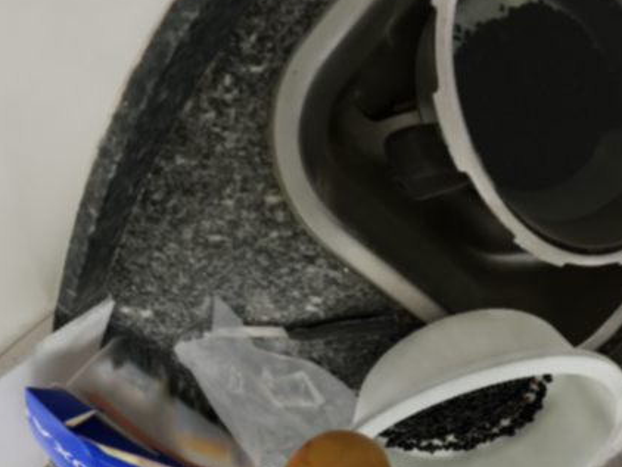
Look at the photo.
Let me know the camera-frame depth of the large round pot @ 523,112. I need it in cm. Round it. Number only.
26
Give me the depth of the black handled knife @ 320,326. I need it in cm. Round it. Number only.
26
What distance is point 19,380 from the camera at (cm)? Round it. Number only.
19
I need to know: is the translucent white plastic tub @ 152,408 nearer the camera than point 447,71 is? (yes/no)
No
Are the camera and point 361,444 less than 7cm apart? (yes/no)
No
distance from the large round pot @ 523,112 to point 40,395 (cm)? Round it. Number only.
48
